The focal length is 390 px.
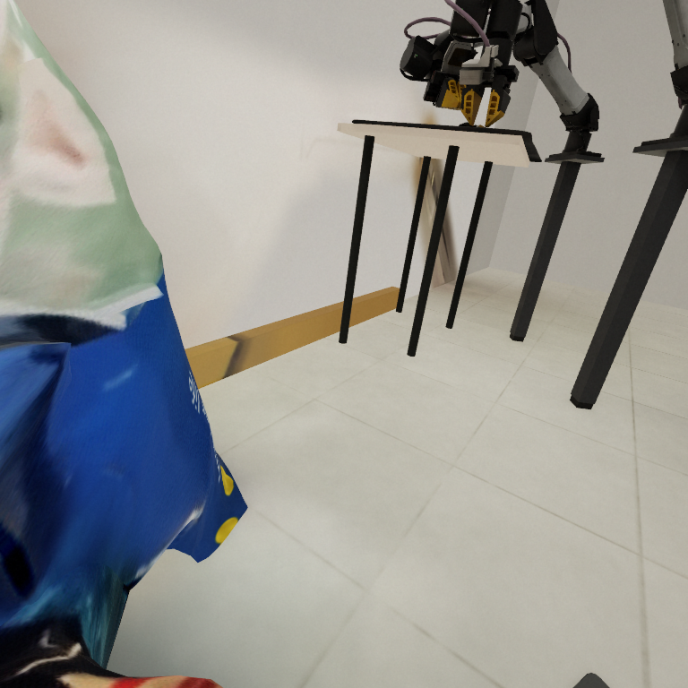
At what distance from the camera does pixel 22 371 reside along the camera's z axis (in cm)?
24.3

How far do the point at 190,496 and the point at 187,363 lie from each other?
16.2 cm

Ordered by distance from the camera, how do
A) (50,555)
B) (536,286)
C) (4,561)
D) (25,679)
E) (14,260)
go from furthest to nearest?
(536,286) → (14,260) → (50,555) → (4,561) → (25,679)

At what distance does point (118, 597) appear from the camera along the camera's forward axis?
0.36m

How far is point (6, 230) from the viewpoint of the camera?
0.29 meters

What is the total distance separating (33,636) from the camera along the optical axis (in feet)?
0.83

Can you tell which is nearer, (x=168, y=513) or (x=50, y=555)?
(x=50, y=555)

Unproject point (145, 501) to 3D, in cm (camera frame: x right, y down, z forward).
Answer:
(-19.9, 15.8, 39.5)

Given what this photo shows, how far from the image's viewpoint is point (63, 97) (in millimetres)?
337

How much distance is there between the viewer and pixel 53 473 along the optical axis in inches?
11.05

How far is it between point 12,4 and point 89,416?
321mm

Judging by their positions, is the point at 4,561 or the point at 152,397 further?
the point at 152,397

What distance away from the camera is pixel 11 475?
0.811 ft

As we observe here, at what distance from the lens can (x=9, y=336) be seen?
0.919 feet

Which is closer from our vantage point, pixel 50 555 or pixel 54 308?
pixel 50 555

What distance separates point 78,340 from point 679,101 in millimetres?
1210

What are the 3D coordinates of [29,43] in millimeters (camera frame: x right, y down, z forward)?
(-248, -236, 309)

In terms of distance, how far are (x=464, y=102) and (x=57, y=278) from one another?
81.3cm

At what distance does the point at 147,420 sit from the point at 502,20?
0.90 meters

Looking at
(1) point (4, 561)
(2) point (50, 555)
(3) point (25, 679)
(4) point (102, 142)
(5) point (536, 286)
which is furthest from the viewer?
(5) point (536, 286)

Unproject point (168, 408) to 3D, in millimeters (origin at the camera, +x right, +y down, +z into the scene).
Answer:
(-191, 71, 428)

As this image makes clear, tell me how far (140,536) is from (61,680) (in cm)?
17.4

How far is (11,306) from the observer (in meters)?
0.30
